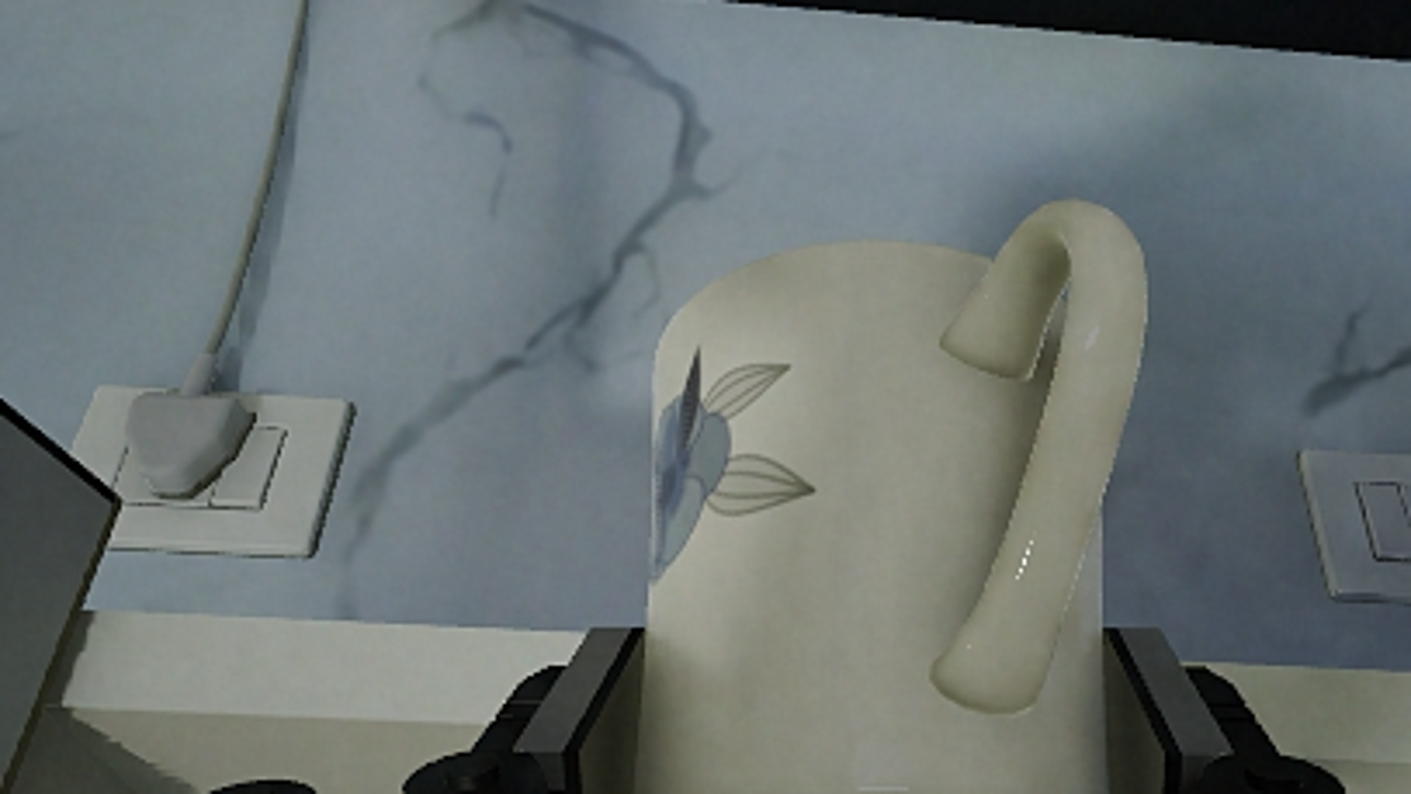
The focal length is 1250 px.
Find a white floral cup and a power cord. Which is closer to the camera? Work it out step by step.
White floral cup: at (864, 417), depth ≈ 13.8 cm
Power cord: at (168, 452), depth ≈ 56.4 cm
Comparison: 13.8 < 56.4
Closer: white floral cup
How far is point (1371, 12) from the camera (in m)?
0.836
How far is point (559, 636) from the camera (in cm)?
26.7
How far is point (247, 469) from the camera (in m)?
0.586
